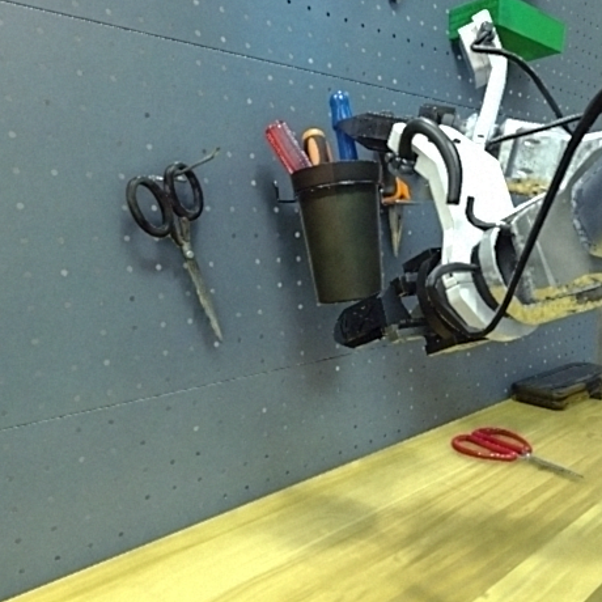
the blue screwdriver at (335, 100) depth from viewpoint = 497 millimetres
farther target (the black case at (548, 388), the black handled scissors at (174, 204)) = The black case
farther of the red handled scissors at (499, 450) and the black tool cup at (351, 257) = The red handled scissors
